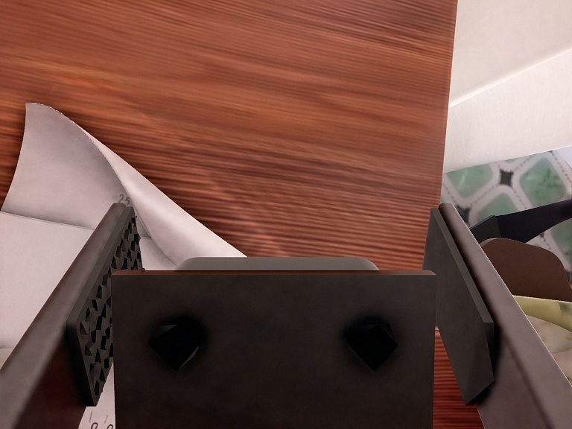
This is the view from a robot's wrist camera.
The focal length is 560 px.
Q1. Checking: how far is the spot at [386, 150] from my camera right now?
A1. 336 millimetres

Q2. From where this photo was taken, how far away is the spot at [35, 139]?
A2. 274 millimetres

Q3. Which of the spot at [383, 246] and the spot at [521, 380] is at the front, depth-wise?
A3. the spot at [521, 380]

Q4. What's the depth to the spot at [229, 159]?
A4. 309 millimetres

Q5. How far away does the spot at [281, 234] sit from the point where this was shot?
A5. 316 millimetres

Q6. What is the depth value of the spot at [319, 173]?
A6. 323 millimetres

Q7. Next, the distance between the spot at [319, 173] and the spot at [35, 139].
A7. 151 millimetres

